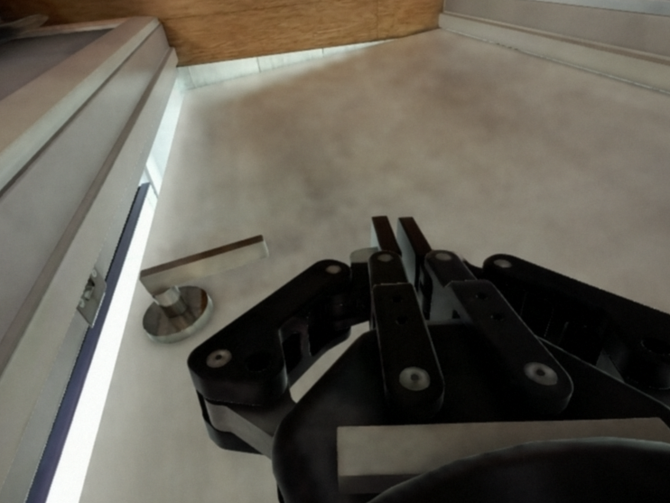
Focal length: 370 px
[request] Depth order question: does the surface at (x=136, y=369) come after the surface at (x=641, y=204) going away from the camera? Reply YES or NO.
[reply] NO
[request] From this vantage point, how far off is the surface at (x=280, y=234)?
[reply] 465 mm
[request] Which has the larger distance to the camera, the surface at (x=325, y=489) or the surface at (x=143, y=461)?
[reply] the surface at (x=143, y=461)
